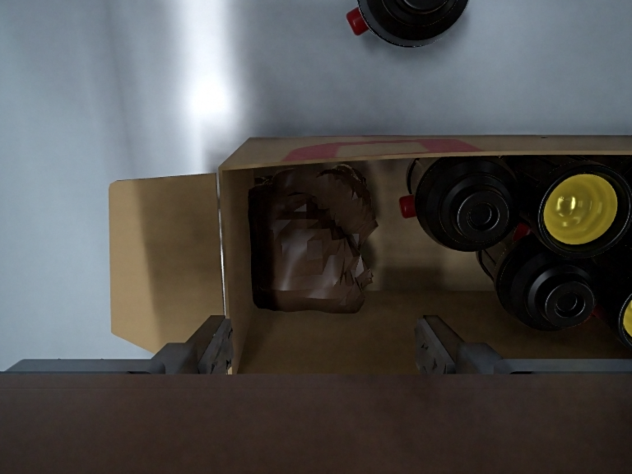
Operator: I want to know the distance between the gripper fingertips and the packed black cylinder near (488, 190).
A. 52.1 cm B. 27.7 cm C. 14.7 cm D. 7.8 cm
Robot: D. 7.8 cm
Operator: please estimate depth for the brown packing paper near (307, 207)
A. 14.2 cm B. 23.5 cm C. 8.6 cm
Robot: B. 23.5 cm
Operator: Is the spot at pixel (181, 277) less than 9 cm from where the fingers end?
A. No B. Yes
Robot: B. Yes
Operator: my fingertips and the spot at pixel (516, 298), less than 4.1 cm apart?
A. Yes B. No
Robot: B. No
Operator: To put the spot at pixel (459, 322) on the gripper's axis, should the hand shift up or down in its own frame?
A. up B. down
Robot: B. down
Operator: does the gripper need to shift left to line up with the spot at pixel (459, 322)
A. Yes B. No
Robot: B. No
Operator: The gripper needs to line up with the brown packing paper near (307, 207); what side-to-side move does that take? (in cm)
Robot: left by 0.6 cm
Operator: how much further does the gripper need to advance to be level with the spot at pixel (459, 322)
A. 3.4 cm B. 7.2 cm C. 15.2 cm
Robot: B. 7.2 cm
